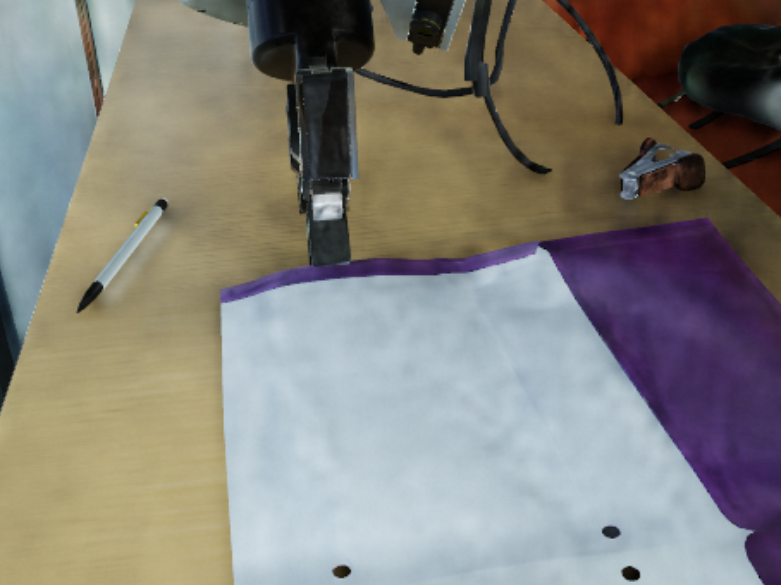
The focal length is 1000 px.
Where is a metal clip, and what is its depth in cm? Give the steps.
Position in the image: (688, 179)
Opposite edges: (622, 171), (703, 159)
Size in the image = sqrt((703 - 622)^2 + (171 - 159)^2) = 82 px
True size ≈ 5.2 cm
Depth = focal length * true size / size in the image = 1000 * 5.2 / 82 = 63.4 cm
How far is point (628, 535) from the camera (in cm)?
38.8
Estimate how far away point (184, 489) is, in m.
0.44
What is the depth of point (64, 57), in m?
1.15
